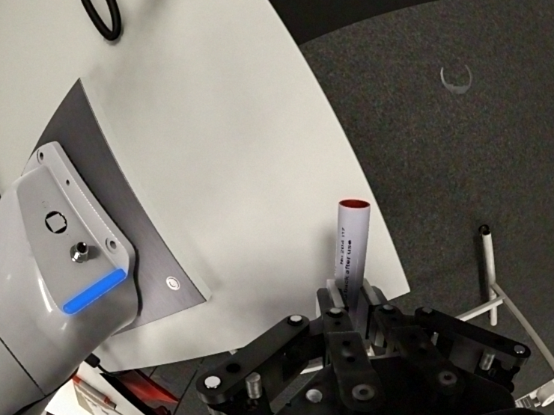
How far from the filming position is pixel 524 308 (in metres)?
0.930

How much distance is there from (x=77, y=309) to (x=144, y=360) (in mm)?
218

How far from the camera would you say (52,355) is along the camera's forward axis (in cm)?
13.3

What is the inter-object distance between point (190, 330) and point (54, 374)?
6.48 inches

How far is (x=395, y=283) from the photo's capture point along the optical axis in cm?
21.0

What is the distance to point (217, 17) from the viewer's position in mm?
168

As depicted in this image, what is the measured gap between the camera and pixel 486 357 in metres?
0.067

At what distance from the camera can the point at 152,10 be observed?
0.171m

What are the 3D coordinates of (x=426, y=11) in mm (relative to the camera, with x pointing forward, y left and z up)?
(674, -504, 732)

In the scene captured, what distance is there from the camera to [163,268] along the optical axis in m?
0.230

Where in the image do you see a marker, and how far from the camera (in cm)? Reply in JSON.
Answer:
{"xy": [346, 256], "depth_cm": 13.4}

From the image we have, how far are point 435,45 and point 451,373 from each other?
1.044 metres

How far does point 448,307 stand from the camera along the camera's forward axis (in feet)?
3.321

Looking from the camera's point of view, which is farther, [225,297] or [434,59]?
[434,59]

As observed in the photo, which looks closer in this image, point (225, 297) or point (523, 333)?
point (225, 297)

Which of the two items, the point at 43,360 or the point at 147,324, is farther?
the point at 147,324

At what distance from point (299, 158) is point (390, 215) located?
0.853 meters

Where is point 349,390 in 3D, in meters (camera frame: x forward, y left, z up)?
(0.058, -0.019, -0.049)
